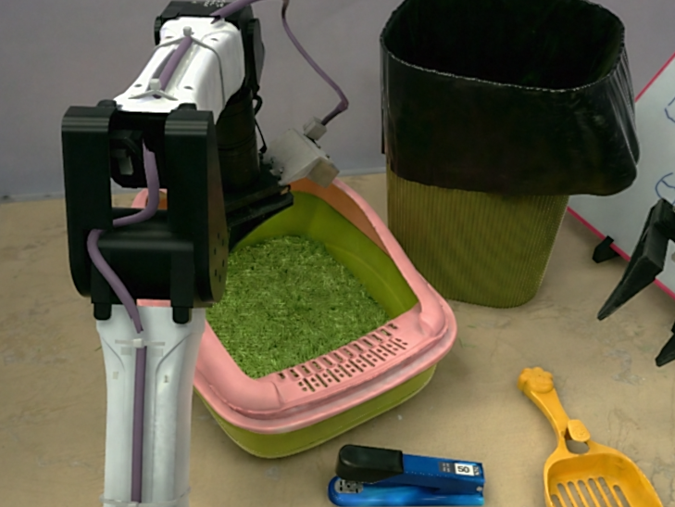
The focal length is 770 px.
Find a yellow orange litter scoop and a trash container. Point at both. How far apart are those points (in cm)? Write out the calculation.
Yellow orange litter scoop: at (635, 495), depth ≈ 76.0 cm
Trash container: at (554, 92), depth ≈ 72.7 cm
Difference in the image plane ≈ 39.7 cm
Depth difference = 76.0 − 72.7 = 3.3 cm
Distance = √(difference in the image plane² + depth difference²) = √(39.7² + 3.3²) = 39.8 cm
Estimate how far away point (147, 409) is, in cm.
50.0
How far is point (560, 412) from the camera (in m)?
0.812
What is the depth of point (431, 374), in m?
0.842
